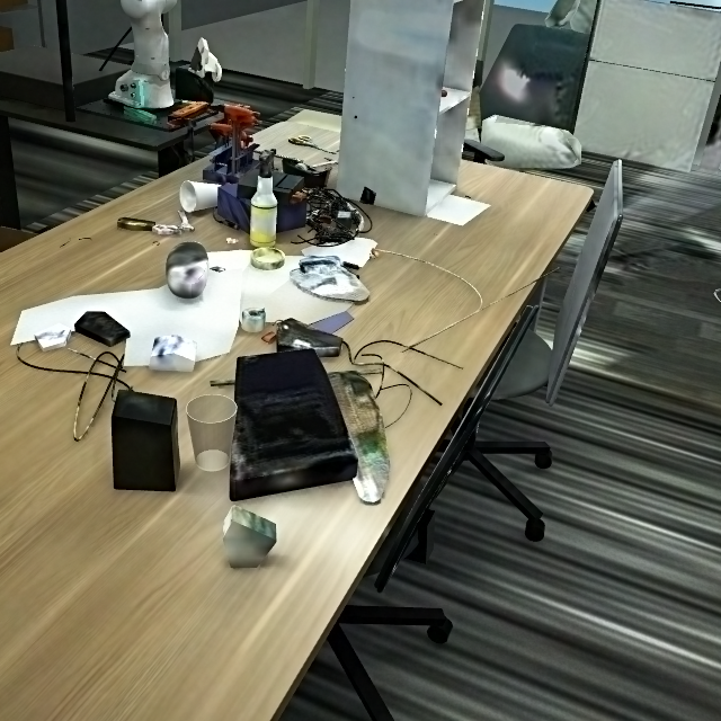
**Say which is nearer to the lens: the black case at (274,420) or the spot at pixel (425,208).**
black case at (274,420)

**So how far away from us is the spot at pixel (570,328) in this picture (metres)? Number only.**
2.15

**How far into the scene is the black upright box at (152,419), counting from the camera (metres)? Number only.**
1.38

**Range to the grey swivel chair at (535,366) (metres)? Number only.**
2.36

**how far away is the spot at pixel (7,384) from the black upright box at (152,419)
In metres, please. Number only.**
0.46

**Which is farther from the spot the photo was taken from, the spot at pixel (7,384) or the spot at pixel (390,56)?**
spot at pixel (390,56)

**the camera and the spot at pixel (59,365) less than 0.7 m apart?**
No

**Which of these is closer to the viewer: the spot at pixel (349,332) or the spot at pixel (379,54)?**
spot at pixel (349,332)

